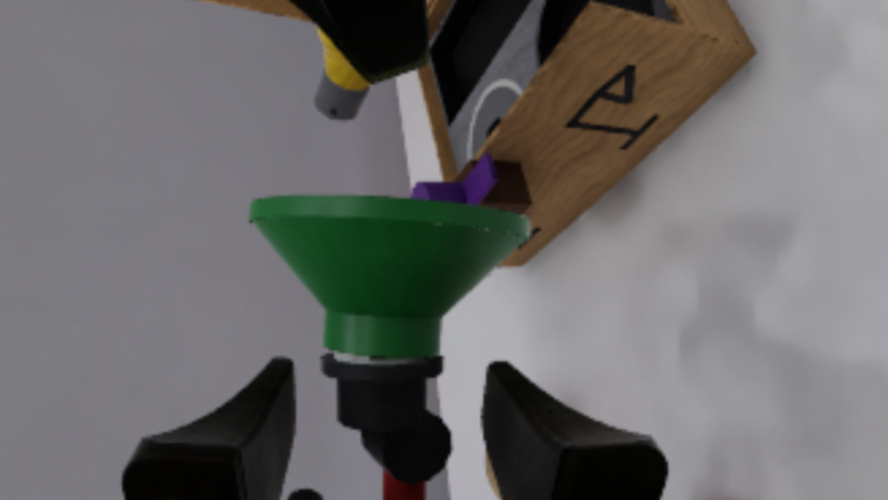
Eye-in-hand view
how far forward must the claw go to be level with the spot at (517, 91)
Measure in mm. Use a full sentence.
The axial distance from the jaws to the spot at (517, 91) is 194 mm.
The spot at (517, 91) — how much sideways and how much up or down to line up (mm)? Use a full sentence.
Lining the jaws up with the spot at (517, 91) requires a translation of 80 mm to the right and 74 mm up.
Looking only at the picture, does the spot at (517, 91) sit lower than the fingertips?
No.
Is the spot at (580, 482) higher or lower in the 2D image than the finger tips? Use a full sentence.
In the 2D image, the spot at (580, 482) appears lower than the finger tips.
